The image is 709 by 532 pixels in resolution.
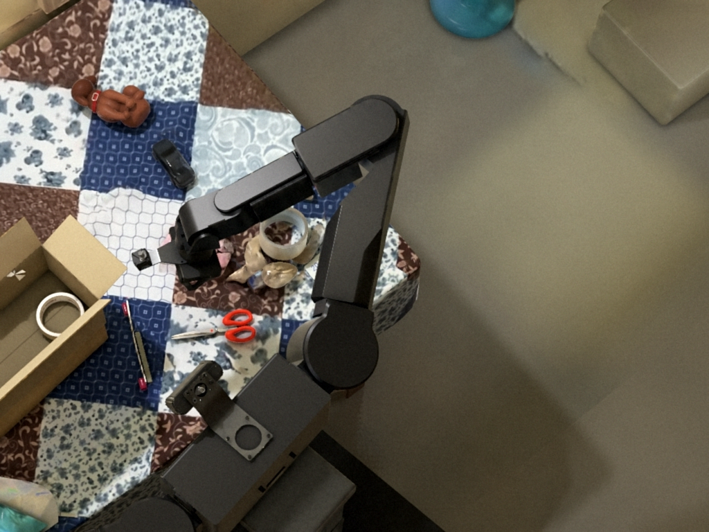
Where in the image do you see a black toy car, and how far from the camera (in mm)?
(174, 163), 2961 mm

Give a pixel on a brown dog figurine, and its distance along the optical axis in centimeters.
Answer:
[133,106], 297.8 centimeters

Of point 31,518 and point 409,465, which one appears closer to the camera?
point 31,518

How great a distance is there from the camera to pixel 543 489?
351.6 cm

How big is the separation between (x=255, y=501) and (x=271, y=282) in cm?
53.8

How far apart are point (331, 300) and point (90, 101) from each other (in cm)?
78.7

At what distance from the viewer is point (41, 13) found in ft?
10.401

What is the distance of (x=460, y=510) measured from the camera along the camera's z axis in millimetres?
3490

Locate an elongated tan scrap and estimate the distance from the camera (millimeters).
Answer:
[250, 258], 2915 millimeters

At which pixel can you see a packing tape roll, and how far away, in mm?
[299,248], 2896 mm

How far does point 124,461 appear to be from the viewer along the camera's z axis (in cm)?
277.0

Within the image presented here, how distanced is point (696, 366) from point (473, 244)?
577 millimetres

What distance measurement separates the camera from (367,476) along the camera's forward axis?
3.264m

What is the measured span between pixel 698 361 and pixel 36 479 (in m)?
1.608

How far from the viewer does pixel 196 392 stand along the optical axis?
2.360m

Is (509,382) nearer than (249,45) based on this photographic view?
Yes

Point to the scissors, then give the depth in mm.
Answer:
(198, 332), 2856 mm

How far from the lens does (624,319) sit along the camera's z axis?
144.96 inches

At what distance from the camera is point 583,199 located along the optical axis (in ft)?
12.457

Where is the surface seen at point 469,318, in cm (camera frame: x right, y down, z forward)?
(26.1, 12.1, 366.6)

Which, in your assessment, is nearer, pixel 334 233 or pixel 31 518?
pixel 334 233

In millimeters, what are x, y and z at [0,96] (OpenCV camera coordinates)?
(-668, -320, 3036)
